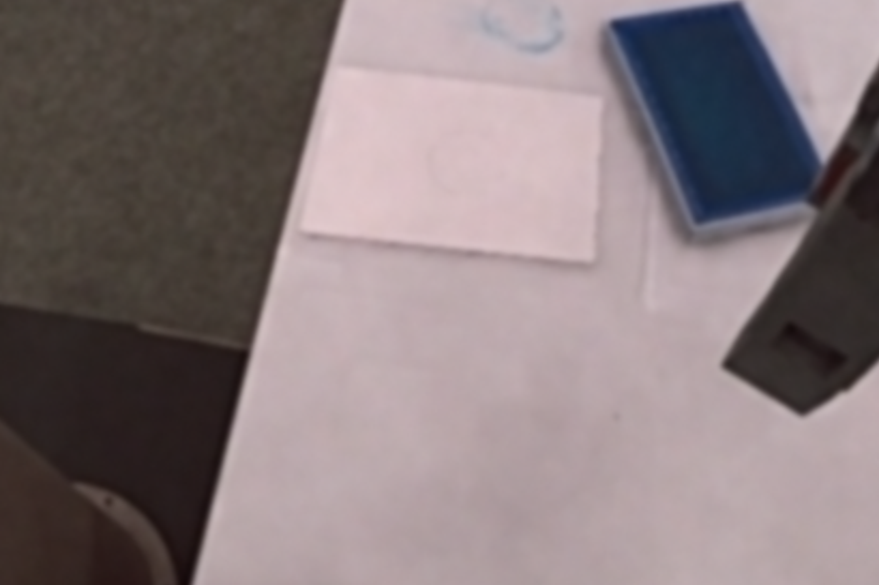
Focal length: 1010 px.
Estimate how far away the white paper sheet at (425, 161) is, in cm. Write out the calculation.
Physical size ≈ 14.6 cm
Endpoints: (317, 149), (597, 180)
Size in pixels = sqrt((597 - 317)^2 + (180 - 149)^2) = 282 px
Depth = focal length * physical size / size in pixels = 1010 * 14.6 / 282 = 52.3 cm
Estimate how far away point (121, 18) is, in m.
1.37
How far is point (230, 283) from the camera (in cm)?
116.1
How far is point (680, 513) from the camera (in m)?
0.42
